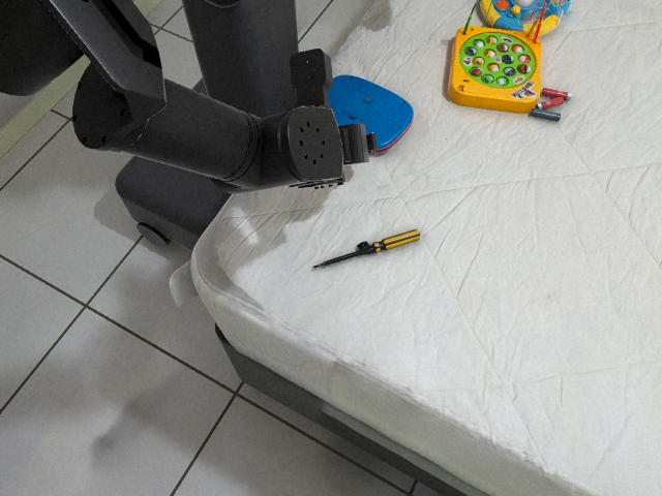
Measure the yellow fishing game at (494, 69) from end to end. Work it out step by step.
Real size: about 16.0 cm
Opposite edges: (451, 64), (540, 75)
Apparent size = sqrt((540 - 451)^2 + (75 - 64)^2) = 90 px
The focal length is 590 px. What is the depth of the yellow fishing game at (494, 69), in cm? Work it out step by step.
Distance from the camera = focal length * real size / apparent size = 590 * 16.0 / 90 = 104.9 cm
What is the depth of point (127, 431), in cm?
142.1
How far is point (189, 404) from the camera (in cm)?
145.2
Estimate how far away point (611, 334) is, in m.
0.86
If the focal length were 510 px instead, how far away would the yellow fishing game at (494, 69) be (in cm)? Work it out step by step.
Distance from the camera = focal length * real size / apparent size = 510 * 16.0 / 90 = 90.7 cm
